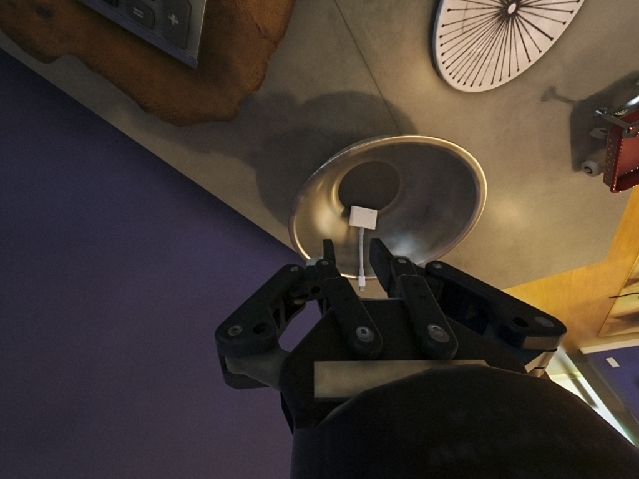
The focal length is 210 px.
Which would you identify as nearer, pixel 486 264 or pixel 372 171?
pixel 372 171

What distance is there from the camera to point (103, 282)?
0.535 feet

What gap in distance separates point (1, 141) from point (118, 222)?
86 millimetres

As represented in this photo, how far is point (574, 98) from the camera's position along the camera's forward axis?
205mm

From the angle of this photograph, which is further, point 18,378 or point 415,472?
point 18,378

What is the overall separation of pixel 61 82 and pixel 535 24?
0.392 meters

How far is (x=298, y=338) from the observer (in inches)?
11.40

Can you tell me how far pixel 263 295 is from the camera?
98 mm

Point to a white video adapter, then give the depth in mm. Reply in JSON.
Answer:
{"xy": [367, 218], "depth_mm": 288}

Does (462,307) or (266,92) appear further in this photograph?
(266,92)

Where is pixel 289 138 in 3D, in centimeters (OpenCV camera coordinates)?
(-3.2, -10.8, 22.5)

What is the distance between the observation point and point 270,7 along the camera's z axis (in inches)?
5.03

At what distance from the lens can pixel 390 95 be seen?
0.199 metres

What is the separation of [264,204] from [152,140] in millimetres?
134

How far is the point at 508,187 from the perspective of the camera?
0.280 meters

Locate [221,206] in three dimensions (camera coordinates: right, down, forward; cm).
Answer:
(-13.7, -4.7, 29.5)

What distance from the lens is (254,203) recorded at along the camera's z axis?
0.939 feet

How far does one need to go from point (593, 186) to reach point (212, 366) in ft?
1.678

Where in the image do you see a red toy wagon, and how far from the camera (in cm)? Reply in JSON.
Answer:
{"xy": [623, 148], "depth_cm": 21.6}
